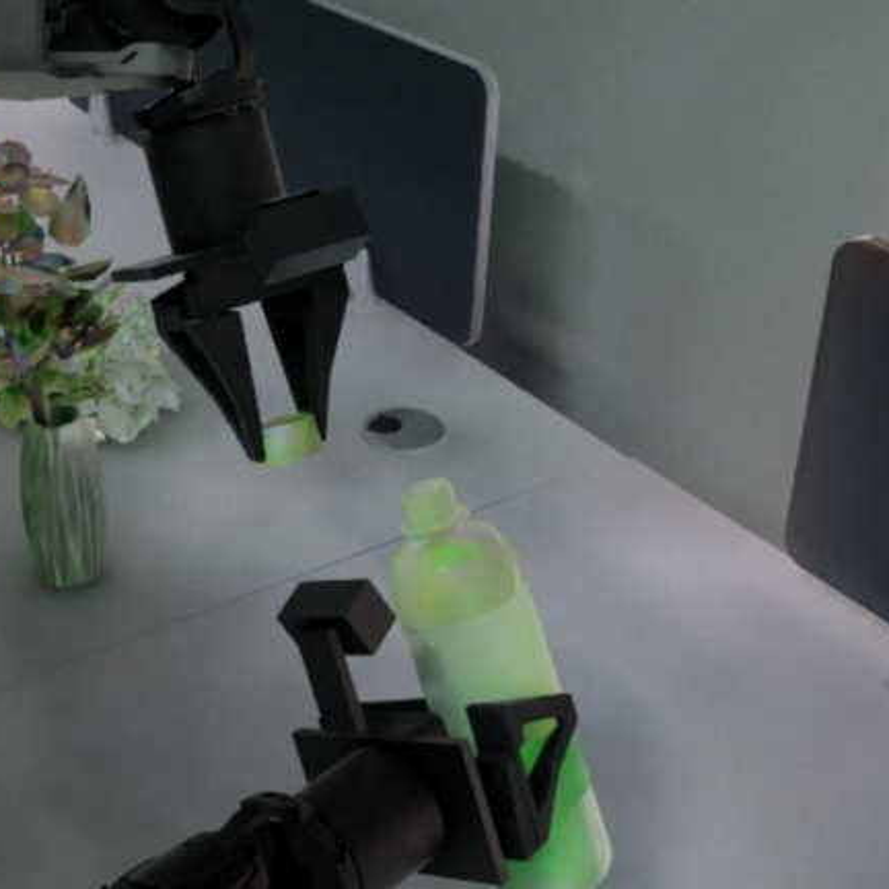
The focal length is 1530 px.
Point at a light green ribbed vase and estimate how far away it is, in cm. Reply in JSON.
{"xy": [54, 478], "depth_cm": 100.3}
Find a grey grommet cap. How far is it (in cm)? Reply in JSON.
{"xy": [418, 433], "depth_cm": 121.8}
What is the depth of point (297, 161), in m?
1.46
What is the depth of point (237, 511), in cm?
113.0
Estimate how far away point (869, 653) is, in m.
0.98
